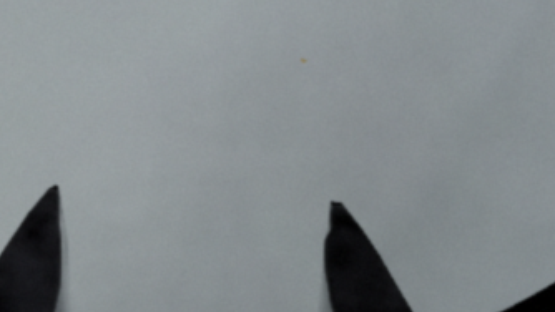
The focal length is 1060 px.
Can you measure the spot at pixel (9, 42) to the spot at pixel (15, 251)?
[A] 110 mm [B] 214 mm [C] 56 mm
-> [B]
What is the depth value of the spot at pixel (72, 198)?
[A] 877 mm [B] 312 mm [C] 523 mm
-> [B]
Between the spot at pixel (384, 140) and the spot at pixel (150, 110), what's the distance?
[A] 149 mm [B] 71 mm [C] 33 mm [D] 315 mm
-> [B]
